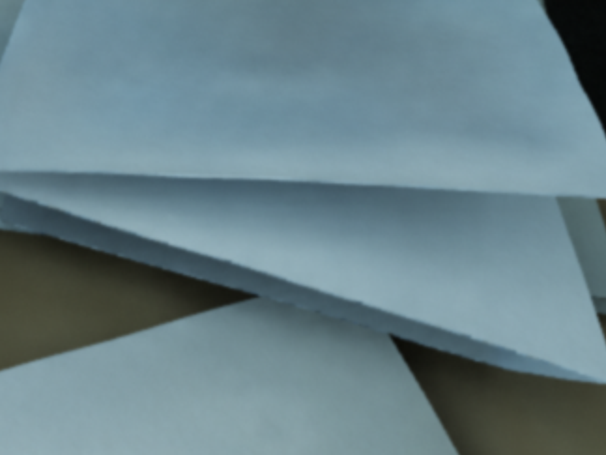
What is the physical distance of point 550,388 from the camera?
9.59 inches

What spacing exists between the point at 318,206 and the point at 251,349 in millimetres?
29

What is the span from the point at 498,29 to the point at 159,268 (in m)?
0.078

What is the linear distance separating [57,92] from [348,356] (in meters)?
0.074

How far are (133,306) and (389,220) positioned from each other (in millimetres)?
51

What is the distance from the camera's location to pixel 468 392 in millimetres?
241

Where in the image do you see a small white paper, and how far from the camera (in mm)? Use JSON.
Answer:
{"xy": [257, 111], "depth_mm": 234}

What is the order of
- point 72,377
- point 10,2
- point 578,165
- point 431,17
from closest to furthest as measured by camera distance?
1. point 578,165
2. point 72,377
3. point 431,17
4. point 10,2

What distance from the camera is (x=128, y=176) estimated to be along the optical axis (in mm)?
237

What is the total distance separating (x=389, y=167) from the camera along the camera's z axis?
0.693 feet

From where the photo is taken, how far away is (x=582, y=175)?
0.663ft

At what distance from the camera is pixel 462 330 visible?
213 millimetres

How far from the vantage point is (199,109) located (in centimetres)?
23.6

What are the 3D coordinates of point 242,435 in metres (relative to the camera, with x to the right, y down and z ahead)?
(-0.010, 0.036, 0.223)

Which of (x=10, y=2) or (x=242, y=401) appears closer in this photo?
(x=242, y=401)

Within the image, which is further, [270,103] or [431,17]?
[431,17]

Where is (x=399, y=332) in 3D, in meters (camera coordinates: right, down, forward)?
(0.018, 0.019, 0.241)

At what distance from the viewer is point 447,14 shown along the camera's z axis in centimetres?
25.7
